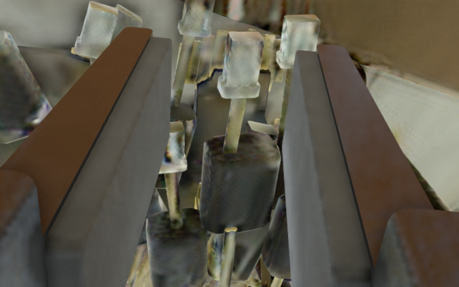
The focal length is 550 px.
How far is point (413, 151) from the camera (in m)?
0.176
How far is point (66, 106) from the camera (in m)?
0.059
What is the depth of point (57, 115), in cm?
5.7
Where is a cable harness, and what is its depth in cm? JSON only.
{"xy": [240, 209], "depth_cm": 12.0}
